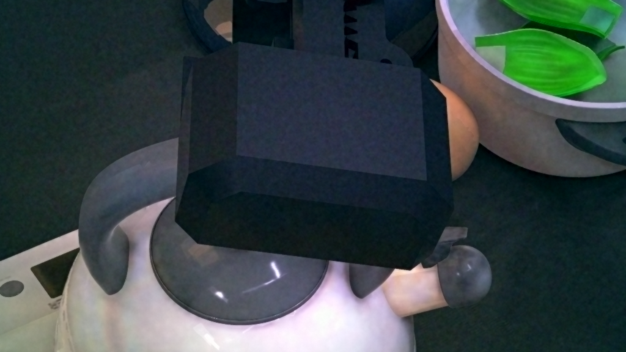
the spot at (13, 328) camera distance - 63.1 centimetres
camera depth of the spot at (80, 7) - 76.9 centimetres
the spot at (411, 90)/the spot at (126, 79) closer to camera - the spot at (411, 90)
